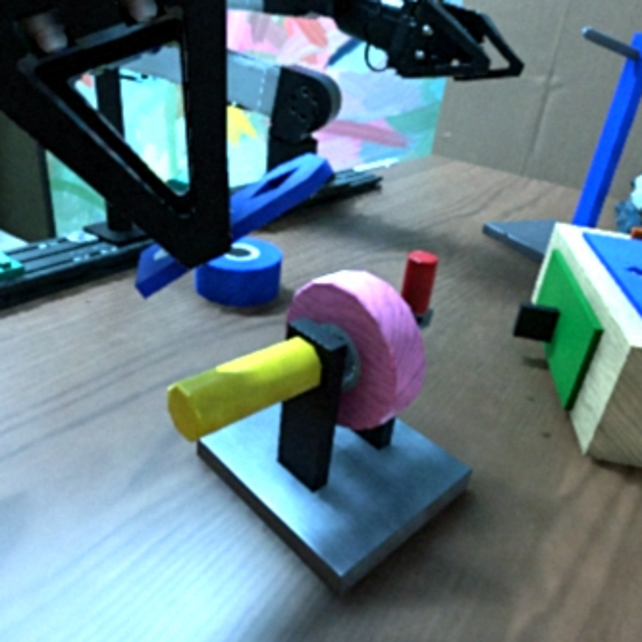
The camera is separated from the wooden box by 31.6 cm.
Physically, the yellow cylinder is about 6.3 cm in length.
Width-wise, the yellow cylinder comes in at 2.2 cm.
